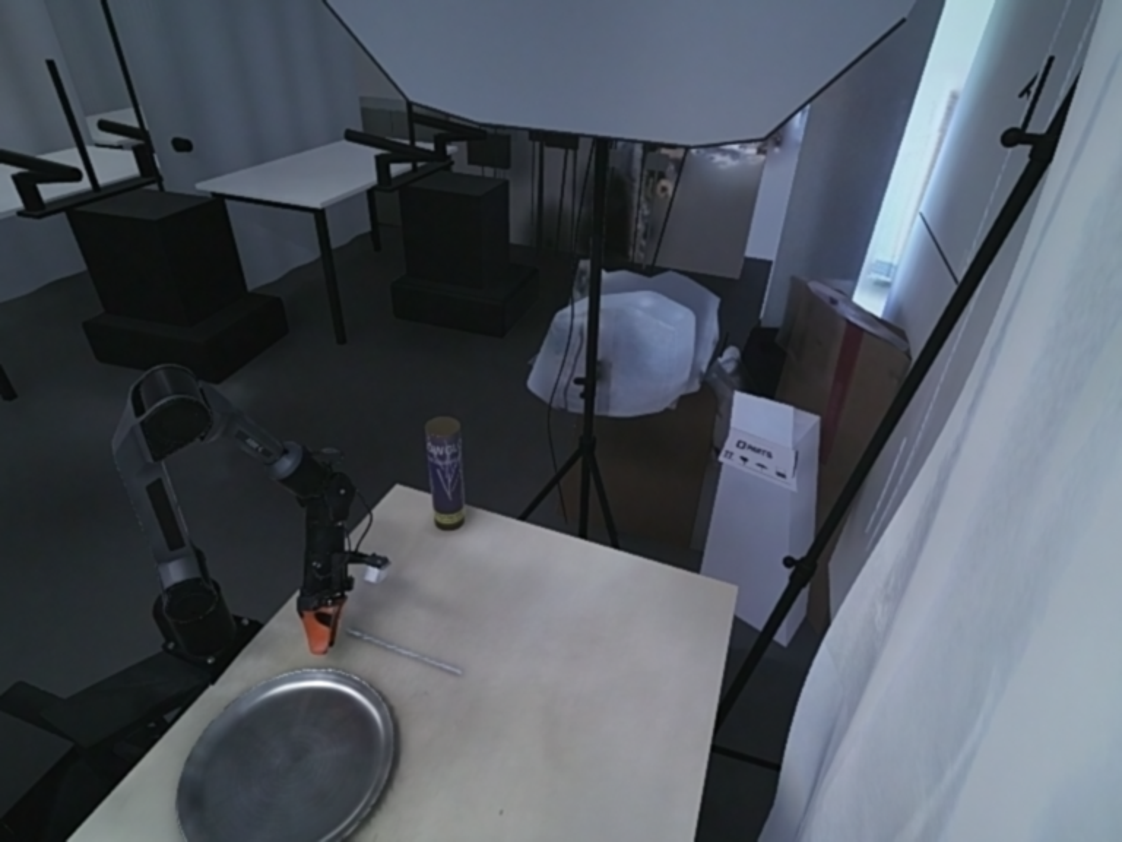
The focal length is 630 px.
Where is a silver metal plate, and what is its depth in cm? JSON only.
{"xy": [276, 756], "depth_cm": 82.4}
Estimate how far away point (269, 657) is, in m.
0.945
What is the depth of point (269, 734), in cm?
84.7
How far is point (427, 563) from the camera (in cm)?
111.0
